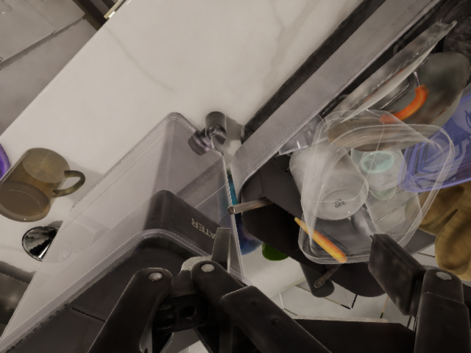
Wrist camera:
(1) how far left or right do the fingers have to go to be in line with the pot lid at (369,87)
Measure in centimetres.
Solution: right 8.2 centimetres
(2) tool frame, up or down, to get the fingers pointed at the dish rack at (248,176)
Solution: down
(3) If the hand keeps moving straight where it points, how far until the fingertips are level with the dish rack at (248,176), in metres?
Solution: 0.182 metres
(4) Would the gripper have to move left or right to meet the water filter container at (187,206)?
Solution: left
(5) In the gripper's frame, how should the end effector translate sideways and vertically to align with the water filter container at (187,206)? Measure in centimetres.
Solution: left 8.2 centimetres / down 2.3 centimetres
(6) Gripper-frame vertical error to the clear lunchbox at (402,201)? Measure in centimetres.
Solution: down 2.1 centimetres
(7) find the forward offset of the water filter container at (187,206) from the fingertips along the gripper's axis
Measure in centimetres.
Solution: 11.5 centimetres
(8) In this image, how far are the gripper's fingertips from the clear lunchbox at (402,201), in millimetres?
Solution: 179 millimetres
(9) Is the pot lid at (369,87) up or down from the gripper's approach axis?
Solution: up
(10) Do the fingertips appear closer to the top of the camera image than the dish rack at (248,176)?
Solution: no
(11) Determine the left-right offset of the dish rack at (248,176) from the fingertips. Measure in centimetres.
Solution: left 2.2 centimetres
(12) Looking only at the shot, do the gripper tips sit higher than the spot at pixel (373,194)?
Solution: no
